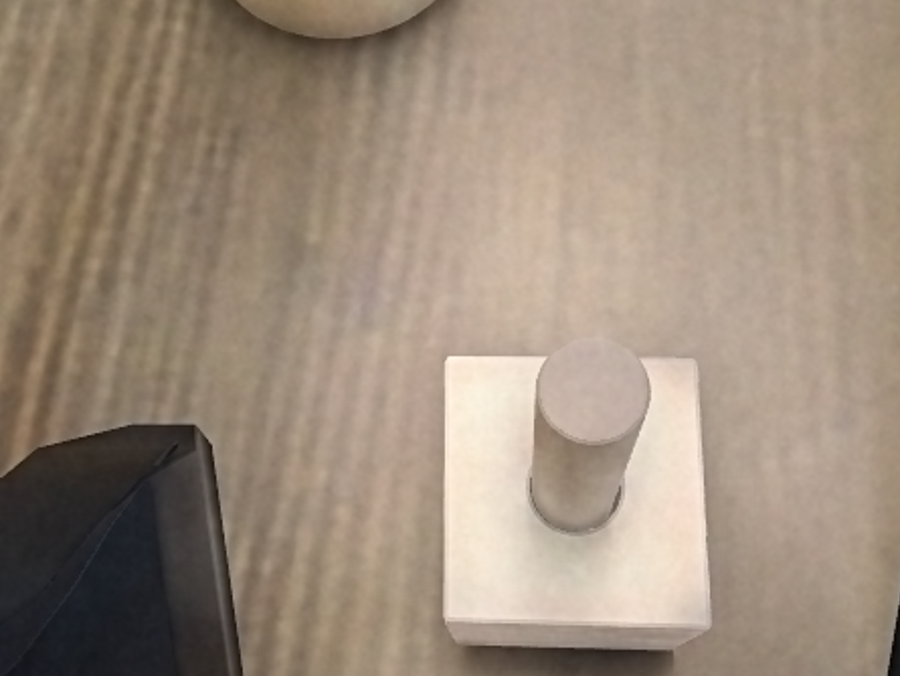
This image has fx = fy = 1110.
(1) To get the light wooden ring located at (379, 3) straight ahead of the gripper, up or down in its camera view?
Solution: up
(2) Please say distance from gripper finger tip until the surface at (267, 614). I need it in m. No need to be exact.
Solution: 0.07
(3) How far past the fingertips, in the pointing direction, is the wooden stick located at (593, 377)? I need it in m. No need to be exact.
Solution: 0.01
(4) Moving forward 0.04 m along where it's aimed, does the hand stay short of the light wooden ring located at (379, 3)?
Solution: Yes
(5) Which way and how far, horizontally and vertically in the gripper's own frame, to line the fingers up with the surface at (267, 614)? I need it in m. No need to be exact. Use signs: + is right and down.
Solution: -0.04, 0.04
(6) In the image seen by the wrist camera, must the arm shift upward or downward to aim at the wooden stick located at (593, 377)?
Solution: up
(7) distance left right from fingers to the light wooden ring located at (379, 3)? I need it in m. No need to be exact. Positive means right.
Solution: -0.02
